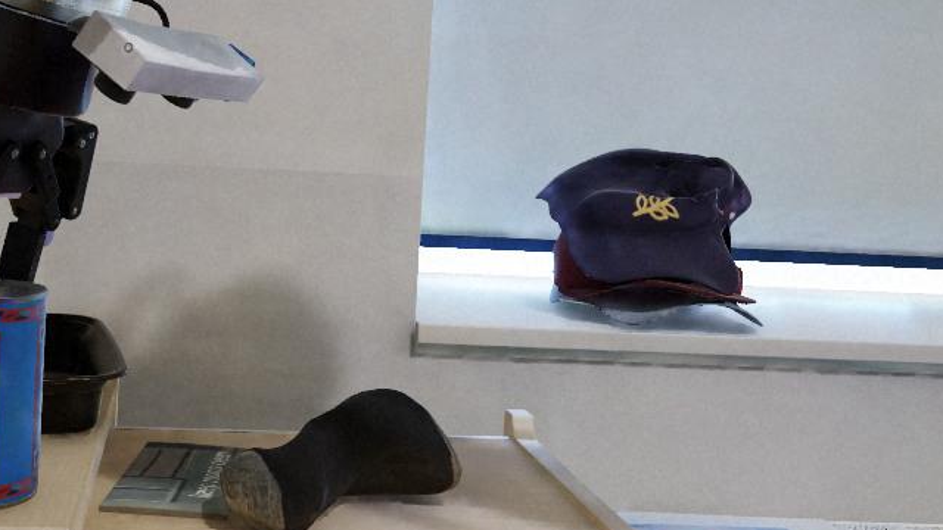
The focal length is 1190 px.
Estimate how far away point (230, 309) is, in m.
1.056
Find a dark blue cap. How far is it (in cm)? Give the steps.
Location: (622, 225)
Edge pixels: (548, 206), (730, 227)
Apparent size = sqrt((730 - 548)^2 + (227 - 206)^2) = 183 px
Real size ≈ 17.8 cm
Distance from the camera = focal length * real size / apparent size = 1190 * 17.8 / 183 = 115.7 cm
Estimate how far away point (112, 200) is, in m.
1.043
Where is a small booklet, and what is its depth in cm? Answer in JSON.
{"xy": [145, 490], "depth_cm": 77.0}
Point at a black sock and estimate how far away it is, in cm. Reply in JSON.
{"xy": [404, 455], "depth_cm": 76.4}
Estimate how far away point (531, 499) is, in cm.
81.7
